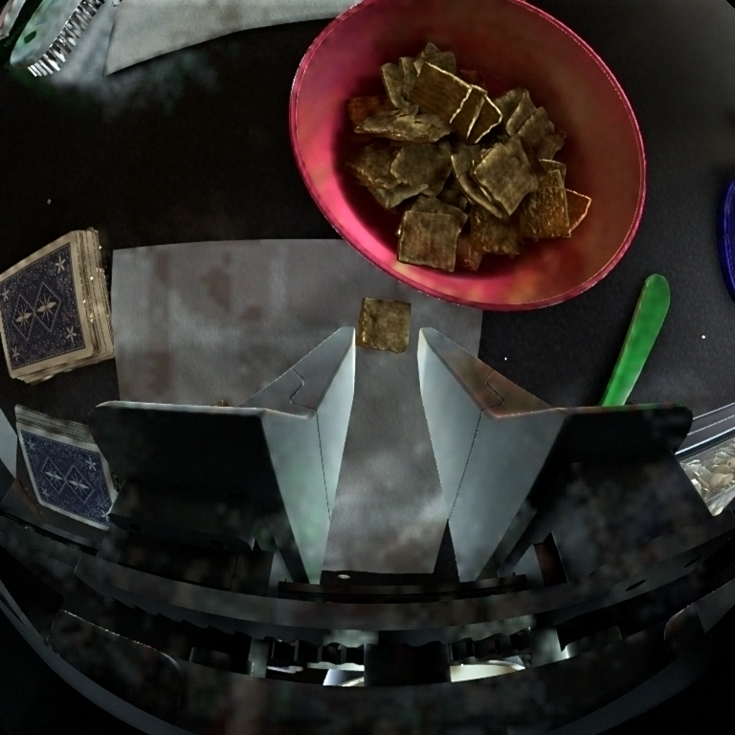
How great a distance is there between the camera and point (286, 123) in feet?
0.395

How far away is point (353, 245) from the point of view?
9.1cm

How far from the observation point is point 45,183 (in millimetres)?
119

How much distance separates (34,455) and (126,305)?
0.134m

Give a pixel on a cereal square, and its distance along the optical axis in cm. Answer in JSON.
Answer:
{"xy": [380, 318], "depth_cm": 13.4}

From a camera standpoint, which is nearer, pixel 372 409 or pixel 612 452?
pixel 612 452

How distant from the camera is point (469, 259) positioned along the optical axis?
12.3 centimetres

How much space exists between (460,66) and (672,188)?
0.129m

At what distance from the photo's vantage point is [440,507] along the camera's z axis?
157 mm

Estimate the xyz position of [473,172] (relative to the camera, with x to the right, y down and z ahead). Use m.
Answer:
(0.035, -0.064, 0.101)

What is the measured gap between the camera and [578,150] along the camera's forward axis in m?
0.110

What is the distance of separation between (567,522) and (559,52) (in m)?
0.154

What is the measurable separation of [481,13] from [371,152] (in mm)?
75

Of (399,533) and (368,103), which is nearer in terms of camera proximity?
(368,103)

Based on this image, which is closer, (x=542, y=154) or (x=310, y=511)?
(x=310, y=511)

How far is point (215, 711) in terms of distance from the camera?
14 mm

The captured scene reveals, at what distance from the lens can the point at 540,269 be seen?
117mm

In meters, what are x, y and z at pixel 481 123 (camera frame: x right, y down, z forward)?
(0.041, -0.088, 0.102)
